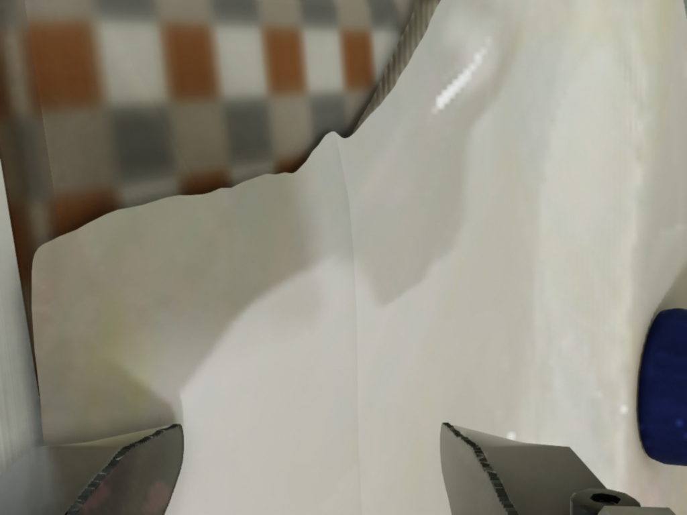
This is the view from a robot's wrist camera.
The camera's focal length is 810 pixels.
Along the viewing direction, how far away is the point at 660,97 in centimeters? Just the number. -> 30.7
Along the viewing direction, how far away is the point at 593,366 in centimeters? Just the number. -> 29.0
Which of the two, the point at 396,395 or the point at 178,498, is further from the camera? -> point at 396,395
